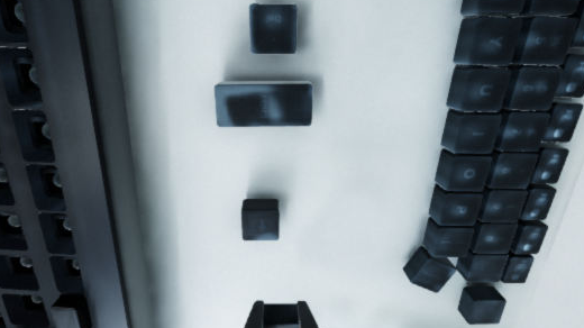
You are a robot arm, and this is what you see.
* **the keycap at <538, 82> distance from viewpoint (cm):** 9.3
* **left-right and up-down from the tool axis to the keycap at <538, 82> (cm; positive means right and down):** 9.2, -8.4
